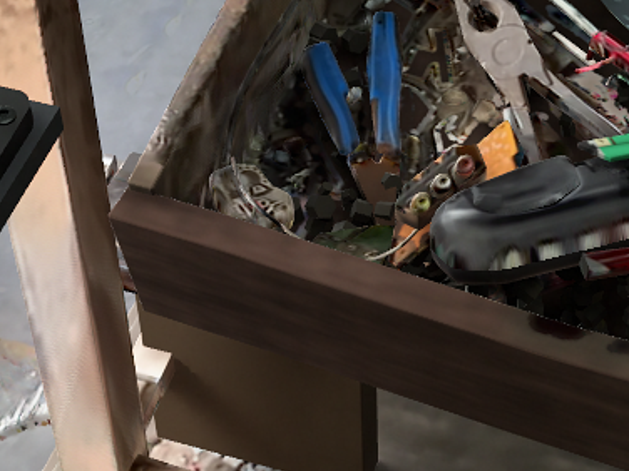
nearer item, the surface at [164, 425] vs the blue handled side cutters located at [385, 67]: the blue handled side cutters located at [385, 67]
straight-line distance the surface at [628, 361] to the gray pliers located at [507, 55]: 21.5 centimetres
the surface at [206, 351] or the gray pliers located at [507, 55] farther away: the surface at [206, 351]
